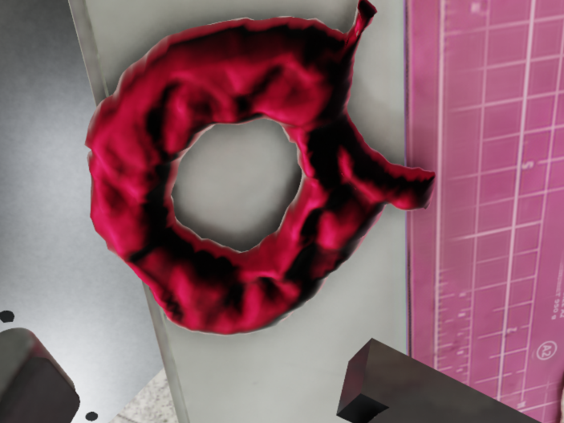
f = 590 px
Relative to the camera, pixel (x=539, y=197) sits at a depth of 0.22 m.
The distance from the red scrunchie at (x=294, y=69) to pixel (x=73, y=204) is 0.39 m.
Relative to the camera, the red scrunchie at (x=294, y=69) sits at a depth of 0.17 m.
